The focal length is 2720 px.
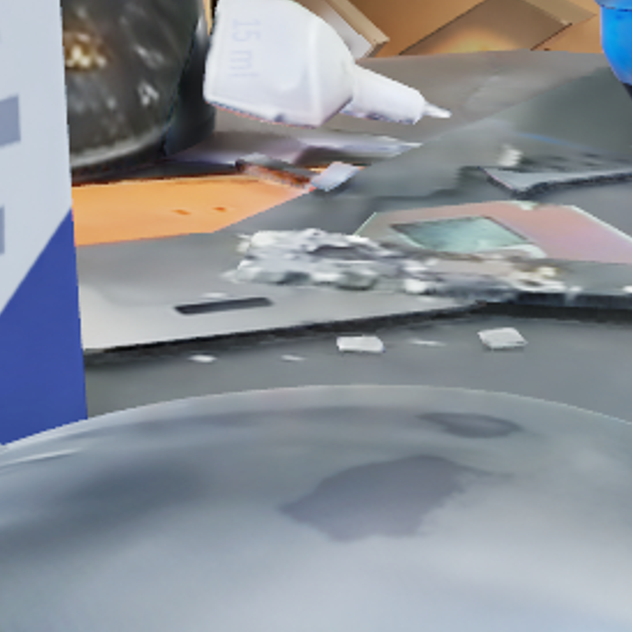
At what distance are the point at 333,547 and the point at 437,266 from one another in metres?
0.18

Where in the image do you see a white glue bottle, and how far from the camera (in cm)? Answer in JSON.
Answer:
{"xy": [296, 70], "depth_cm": 48.4}

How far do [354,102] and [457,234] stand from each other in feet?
0.23

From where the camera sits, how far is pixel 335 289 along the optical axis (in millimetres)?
401

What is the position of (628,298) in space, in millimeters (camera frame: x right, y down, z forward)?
(45, -2, 390)

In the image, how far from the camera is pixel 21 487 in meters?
0.25

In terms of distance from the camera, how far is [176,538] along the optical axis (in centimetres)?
23.4

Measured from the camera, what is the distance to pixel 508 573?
0.741ft

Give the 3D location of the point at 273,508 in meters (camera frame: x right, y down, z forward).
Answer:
(-0.004, 0.017, 0.234)

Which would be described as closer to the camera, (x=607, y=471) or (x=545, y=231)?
(x=607, y=471)

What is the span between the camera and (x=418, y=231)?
1.412 feet

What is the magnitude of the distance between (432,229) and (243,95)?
60mm

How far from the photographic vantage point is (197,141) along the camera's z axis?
50.6 cm

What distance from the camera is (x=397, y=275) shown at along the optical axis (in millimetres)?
401

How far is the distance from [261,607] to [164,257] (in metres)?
0.20

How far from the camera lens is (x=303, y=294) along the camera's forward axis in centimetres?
39.9
